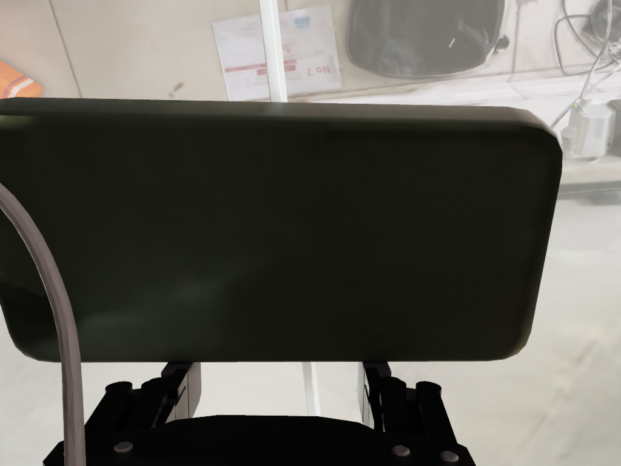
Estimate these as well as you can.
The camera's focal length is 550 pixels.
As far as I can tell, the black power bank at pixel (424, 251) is 15 centimeters from the camera.
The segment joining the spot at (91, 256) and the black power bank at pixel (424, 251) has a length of 9 centimeters.
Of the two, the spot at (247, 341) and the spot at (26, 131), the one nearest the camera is the spot at (26, 131).
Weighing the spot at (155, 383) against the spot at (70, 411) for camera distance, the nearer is the spot at (70, 411).
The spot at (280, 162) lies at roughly 14 centimeters from the camera.
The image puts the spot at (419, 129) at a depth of 13 centimeters.
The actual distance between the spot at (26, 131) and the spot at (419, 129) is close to 10 centimeters.
